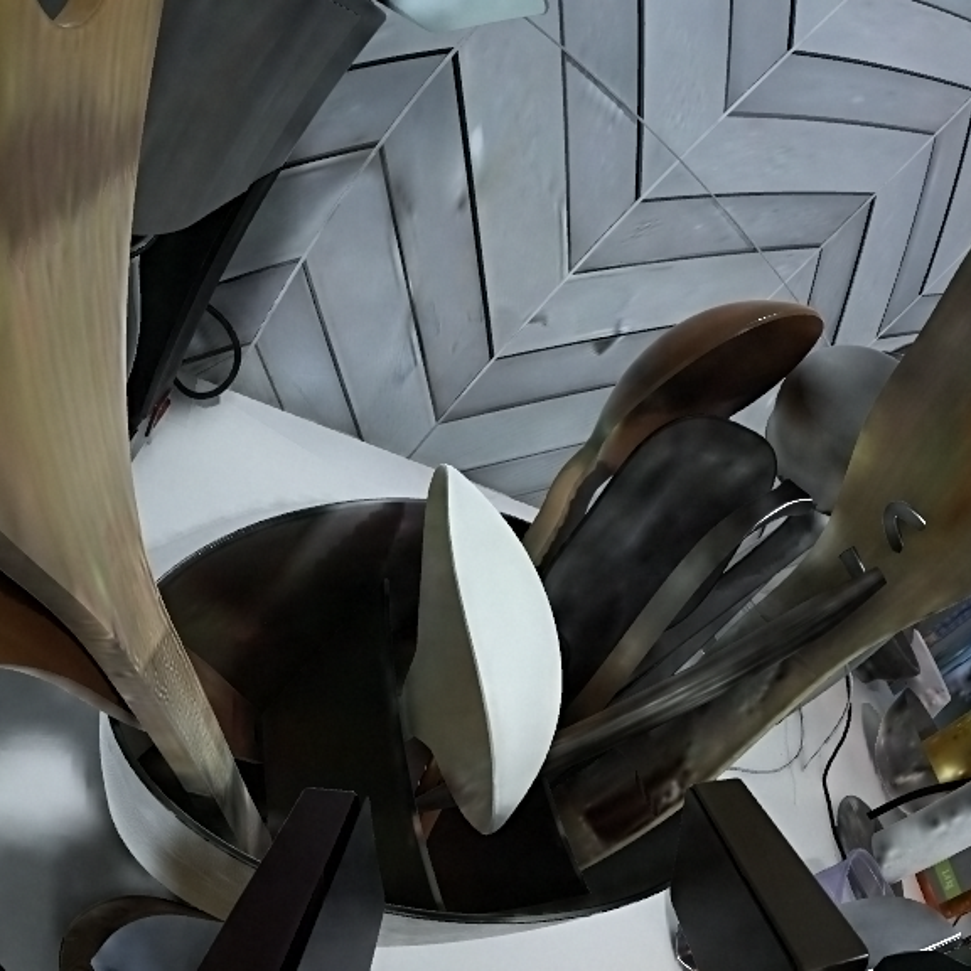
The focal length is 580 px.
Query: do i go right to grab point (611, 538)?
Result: yes
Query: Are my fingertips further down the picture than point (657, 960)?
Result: No.
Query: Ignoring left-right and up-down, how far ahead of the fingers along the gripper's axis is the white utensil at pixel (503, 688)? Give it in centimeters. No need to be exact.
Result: The white utensil at pixel (503, 688): 2 cm.
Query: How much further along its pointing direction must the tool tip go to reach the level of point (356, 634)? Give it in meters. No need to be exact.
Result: 0.11 m or so.
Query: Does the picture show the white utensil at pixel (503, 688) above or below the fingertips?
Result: In the picture, the white utensil at pixel (503, 688) is above the fingertips.
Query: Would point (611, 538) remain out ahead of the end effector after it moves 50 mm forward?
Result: yes
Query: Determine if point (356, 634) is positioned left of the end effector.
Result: yes
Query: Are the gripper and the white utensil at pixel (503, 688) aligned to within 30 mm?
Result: yes
